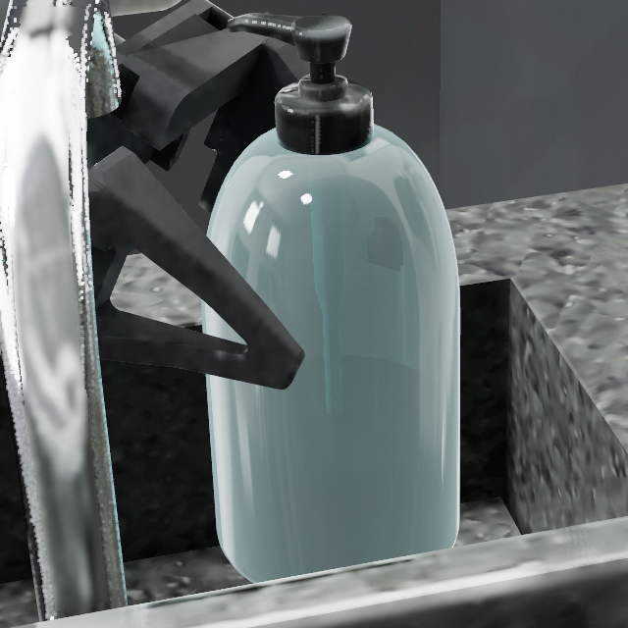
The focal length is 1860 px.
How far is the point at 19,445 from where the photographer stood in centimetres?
35.9

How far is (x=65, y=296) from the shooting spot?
346 millimetres

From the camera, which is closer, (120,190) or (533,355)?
(120,190)

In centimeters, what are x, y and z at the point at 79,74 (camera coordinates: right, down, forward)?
(-4.6, -4.7, 36.5)

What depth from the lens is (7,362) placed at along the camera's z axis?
0.35 m

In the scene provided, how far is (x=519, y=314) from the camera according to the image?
2.497 feet

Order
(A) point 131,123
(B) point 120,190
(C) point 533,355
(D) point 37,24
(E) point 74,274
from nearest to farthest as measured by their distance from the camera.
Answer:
(E) point 74,274
(D) point 37,24
(B) point 120,190
(A) point 131,123
(C) point 533,355

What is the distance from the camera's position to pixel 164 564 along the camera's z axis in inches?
30.78

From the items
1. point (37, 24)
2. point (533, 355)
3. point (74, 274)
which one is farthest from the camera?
point (533, 355)

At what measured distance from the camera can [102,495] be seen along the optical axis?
36.6 centimetres

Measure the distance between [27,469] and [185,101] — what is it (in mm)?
210

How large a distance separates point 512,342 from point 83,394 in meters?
0.44

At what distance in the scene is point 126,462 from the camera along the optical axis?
76.4 cm

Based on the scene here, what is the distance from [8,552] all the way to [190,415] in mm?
96

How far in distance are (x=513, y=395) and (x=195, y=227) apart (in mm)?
299

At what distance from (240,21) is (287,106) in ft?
0.10

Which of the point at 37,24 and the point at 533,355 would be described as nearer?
the point at 37,24

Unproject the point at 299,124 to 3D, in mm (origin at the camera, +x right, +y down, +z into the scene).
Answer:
(-4, -53, 521)

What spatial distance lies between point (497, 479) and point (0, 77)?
1.610 ft

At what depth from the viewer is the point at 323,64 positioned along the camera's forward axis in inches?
20.55

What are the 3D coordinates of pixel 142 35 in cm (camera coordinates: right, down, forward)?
(-5.2, -8.4, 56.0)

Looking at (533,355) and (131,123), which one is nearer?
(131,123)

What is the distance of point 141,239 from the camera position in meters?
0.51
